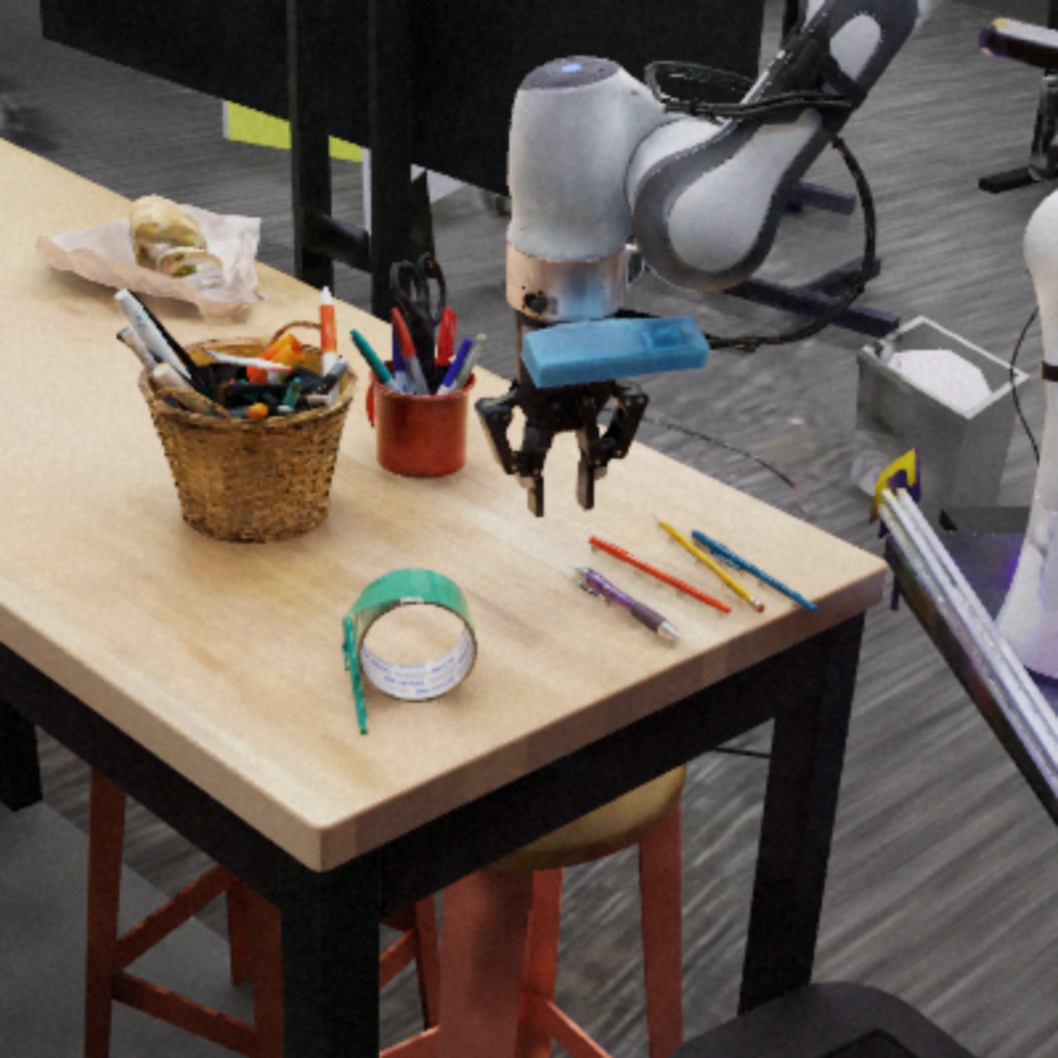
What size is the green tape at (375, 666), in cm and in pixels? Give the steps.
Physical size ≈ 9.5 cm
Edges: (396, 570), (430, 699)
Size in pixels = sqrt((430 - 396)^2 + (699 - 570)^2) = 133 px
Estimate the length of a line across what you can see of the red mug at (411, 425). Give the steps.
Physical size ≈ 8.3 cm
Edges: (371, 425), (469, 427)
Size in pixels = sqrt((469 - 371)^2 + (427 - 425)^2) = 98 px
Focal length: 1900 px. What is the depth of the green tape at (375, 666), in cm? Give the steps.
Distance from the camera = focal length * physical size / size in pixels = 1900 * 9.5 / 133 = 135.7 cm
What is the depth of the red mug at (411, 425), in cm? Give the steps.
Distance from the camera = focal length * physical size / size in pixels = 1900 * 8.3 / 98 = 160.9 cm
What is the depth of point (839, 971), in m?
2.710
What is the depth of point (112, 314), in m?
1.899
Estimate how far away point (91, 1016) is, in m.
2.230
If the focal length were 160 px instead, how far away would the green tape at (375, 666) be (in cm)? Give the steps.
Distance from the camera = focal length * physical size / size in pixels = 160 * 9.5 / 133 = 11.4 cm
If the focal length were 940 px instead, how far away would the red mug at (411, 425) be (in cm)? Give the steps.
Distance from the camera = focal length * physical size / size in pixels = 940 * 8.3 / 98 = 79.6 cm
